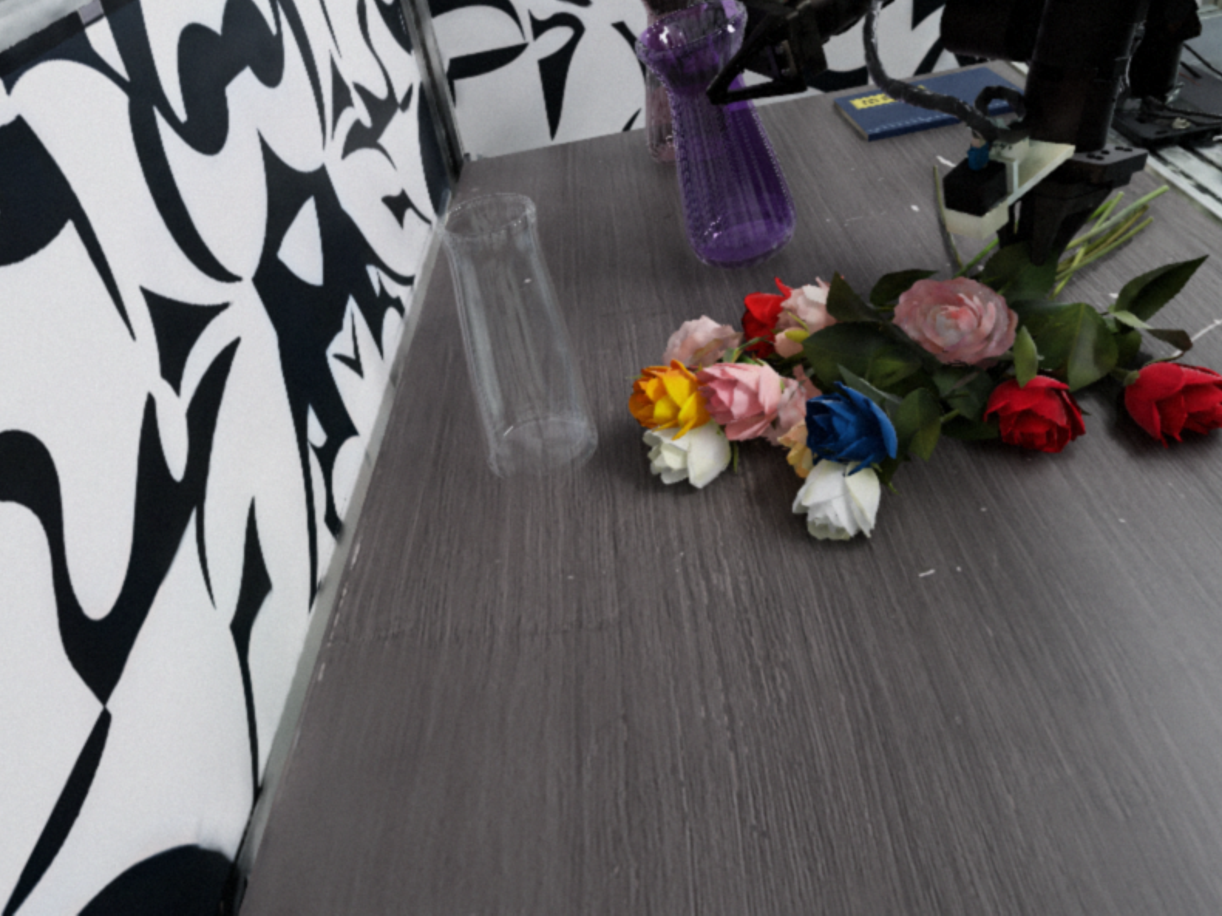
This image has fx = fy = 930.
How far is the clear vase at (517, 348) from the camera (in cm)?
66.0
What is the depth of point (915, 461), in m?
0.622
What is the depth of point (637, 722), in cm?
50.3
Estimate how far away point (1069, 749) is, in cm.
44.1
